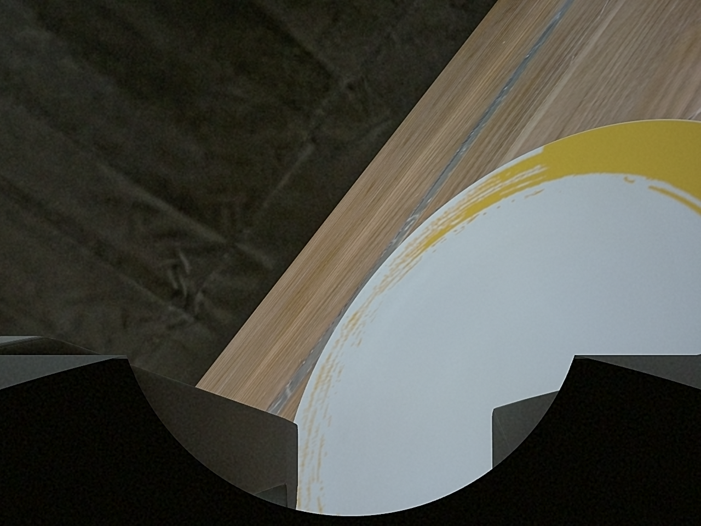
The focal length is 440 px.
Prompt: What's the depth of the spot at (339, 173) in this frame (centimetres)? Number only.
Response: 65

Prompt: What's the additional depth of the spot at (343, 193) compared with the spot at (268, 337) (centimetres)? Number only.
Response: 17

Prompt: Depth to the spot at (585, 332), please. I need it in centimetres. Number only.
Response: 17

